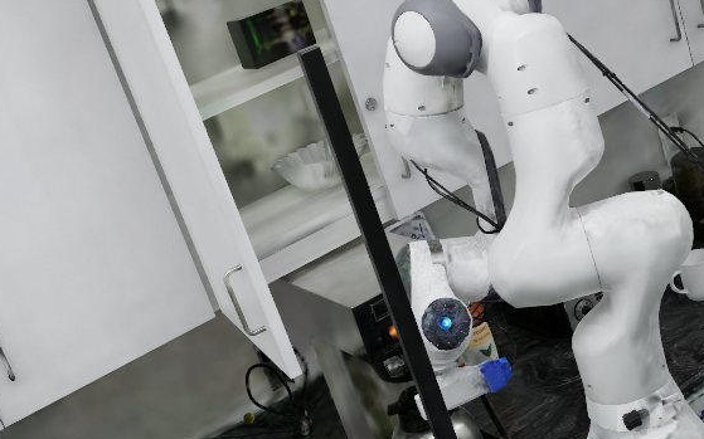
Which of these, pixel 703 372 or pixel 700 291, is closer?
pixel 703 372

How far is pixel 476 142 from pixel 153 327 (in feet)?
2.338

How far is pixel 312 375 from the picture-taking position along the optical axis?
2.220 m

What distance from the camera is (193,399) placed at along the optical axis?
2.387m

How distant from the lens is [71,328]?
1.910 metres

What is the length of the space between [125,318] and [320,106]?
33.88 inches

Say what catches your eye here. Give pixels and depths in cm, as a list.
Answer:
- dark box (268, 34): 220.0 cm
- cabinet door (237, 294): 180.6 cm

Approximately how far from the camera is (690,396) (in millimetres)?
2214

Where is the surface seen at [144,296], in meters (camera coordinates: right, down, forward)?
(-0.354, 0.131, 1.965)

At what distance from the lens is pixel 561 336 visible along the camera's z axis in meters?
2.523

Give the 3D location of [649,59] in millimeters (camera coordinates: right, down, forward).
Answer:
(629, -338, 2447)

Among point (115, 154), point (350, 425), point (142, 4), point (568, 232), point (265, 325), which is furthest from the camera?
point (350, 425)

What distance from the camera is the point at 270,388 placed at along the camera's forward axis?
8.103 ft

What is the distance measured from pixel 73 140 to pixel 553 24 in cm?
86.0

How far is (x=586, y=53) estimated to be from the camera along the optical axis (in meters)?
1.453

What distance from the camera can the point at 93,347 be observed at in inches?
76.09

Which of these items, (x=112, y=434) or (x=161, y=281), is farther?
(x=112, y=434)

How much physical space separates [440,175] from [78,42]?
2.427 ft
